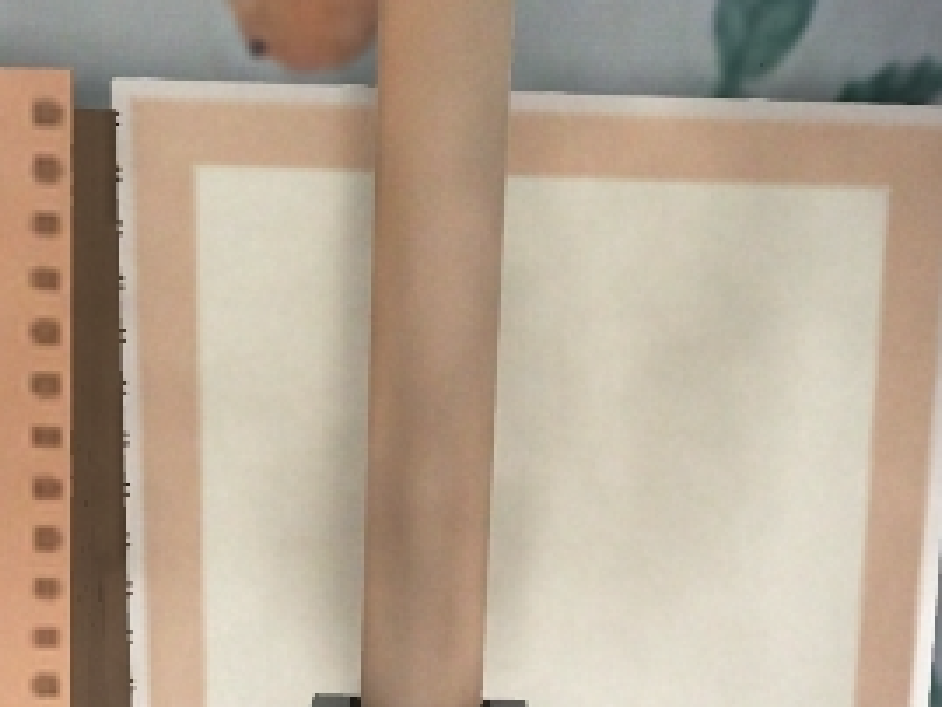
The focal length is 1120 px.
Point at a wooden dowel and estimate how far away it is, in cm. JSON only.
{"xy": [456, 155], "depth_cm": 13.2}
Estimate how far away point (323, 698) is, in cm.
15.0
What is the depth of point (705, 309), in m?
0.18
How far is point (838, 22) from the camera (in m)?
0.18
